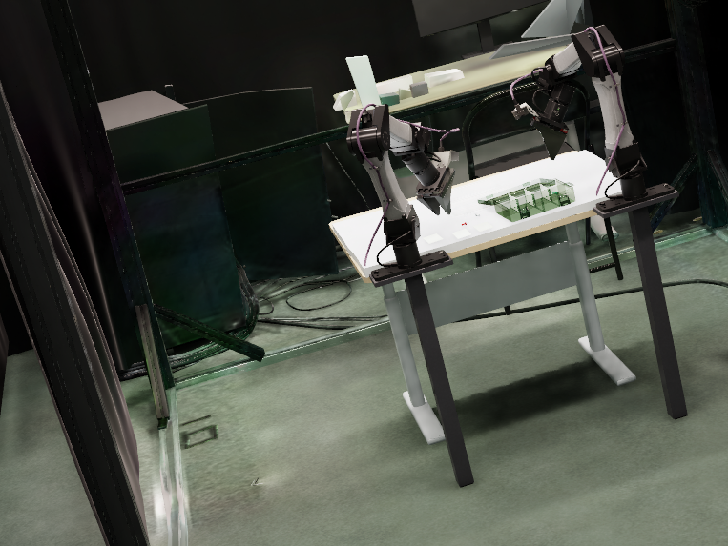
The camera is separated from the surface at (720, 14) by 520cm.
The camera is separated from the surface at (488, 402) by 451cm.
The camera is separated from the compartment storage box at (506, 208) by 403cm.
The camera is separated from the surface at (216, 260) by 544cm.
